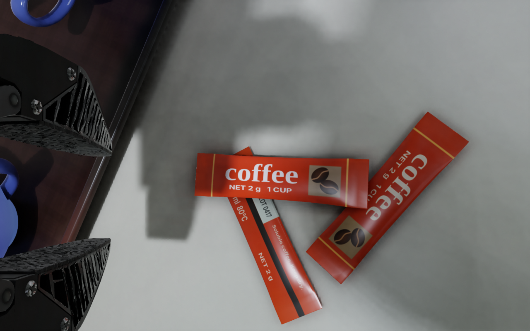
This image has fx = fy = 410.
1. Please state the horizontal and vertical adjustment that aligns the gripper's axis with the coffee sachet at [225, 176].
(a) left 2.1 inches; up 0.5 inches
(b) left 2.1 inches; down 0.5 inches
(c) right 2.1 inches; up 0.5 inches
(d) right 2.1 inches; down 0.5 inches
c
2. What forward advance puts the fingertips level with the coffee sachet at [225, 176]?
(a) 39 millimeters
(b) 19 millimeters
a
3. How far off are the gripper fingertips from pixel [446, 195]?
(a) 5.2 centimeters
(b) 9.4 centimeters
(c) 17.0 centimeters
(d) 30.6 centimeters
c
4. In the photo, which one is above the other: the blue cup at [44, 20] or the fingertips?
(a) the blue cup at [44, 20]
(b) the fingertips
a
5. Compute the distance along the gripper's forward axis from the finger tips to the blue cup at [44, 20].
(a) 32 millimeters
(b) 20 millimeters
a
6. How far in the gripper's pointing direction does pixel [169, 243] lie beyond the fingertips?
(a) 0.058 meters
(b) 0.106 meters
a
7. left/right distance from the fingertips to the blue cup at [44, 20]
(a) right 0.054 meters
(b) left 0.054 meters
b
